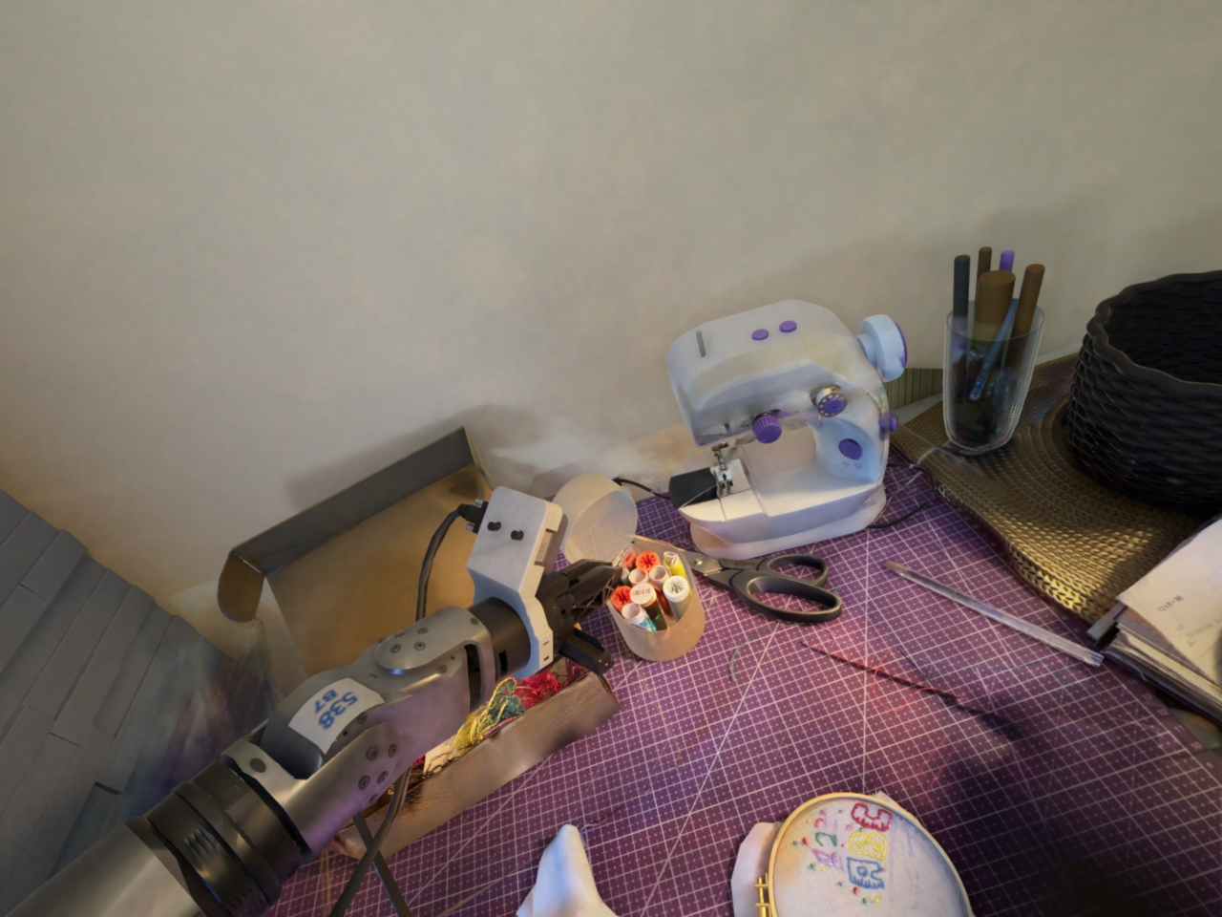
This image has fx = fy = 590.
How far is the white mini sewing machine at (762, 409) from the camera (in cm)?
49.9
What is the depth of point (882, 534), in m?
0.491
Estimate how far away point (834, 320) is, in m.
0.443
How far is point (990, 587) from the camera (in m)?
0.431
